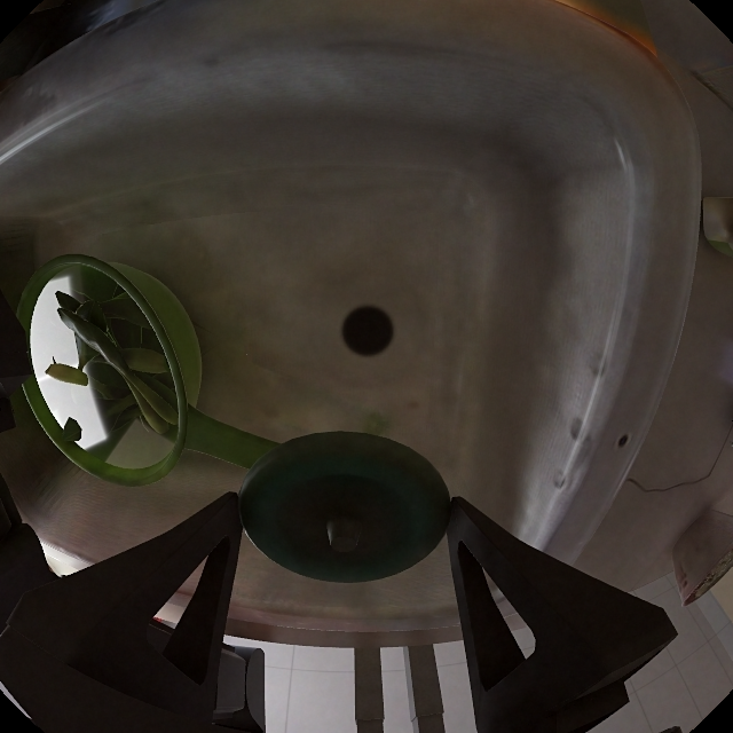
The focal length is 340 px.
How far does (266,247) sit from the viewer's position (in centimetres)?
23.4

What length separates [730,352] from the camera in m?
0.166

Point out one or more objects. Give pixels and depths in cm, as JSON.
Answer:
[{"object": "green drain strainer", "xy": [368, 482], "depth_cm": 9.5}, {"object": "leafy vegetable stem", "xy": [54, 369], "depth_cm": 16.5}]

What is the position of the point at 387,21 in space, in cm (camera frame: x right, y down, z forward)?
(0.6, -10.0, 6.1)

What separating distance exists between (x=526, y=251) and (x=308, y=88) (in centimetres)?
13.5

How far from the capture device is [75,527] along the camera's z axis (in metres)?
0.197

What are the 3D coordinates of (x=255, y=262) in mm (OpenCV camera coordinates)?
(-84, -79, 238)

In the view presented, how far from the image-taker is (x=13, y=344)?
0.243 feet

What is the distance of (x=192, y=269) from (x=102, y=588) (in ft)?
0.815

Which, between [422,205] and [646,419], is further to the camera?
[422,205]

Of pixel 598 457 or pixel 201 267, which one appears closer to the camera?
pixel 598 457

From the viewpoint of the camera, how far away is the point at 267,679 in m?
0.931

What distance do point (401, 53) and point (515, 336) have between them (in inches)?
6.17

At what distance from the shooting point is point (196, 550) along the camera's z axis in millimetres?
67

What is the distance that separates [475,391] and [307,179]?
0.650ft

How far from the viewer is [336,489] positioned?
0.313 feet

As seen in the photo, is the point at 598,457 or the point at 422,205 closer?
the point at 598,457

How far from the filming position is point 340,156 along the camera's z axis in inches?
6.87
